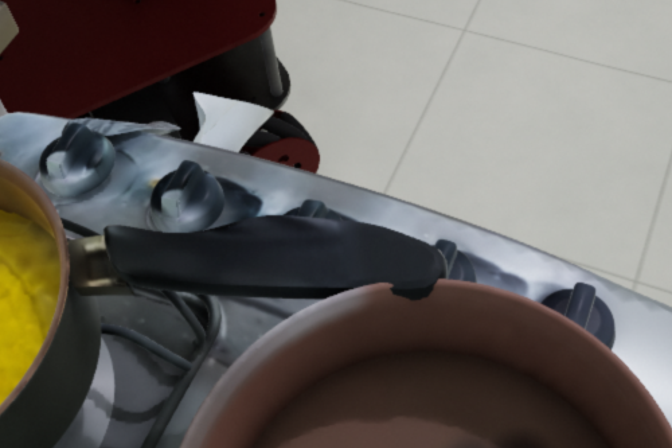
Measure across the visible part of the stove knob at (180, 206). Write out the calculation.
Physical size ≈ 4.5 cm
Endpoints: (156, 226), (214, 179)
Size in pixels = √((214 - 156)² + (226 - 179)²) = 75 px
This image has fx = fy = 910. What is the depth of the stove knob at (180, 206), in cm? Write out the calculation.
Depth = focal length · physical size / size in pixels = 910 · 4.5 / 75 = 54.6 cm
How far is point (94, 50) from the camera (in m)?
1.402
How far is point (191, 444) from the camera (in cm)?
35.7
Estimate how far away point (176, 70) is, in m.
1.375
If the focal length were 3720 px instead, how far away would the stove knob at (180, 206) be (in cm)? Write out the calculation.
Depth = focal length · physical size / size in pixels = 3720 · 4.5 / 75 = 223.2 cm
